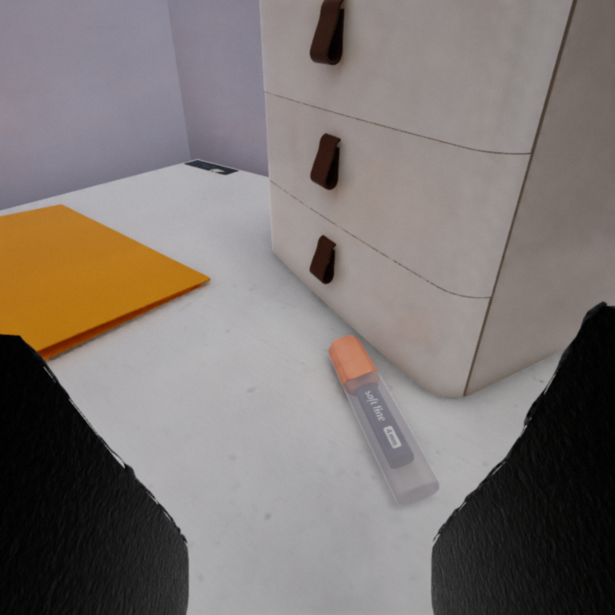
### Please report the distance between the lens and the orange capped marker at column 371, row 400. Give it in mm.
About 253 mm.

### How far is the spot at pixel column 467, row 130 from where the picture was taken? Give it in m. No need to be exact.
About 0.20 m.

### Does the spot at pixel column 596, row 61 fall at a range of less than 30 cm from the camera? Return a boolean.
True

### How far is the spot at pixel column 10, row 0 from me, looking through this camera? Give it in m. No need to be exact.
About 0.52 m.

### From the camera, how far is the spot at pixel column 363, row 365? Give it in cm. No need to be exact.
About 27 cm.

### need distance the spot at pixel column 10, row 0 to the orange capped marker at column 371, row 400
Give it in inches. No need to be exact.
About 26 in.

